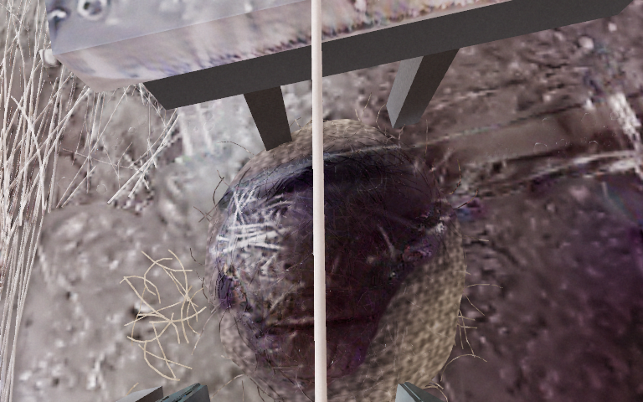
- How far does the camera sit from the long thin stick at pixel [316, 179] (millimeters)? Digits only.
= 140
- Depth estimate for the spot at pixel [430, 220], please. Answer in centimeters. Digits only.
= 56.0
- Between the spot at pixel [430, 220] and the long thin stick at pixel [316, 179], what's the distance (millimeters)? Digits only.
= 447
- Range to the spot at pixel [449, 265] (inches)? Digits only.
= 22.8
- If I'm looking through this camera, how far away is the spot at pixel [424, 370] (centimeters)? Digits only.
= 56.5
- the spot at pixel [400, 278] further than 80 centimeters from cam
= no
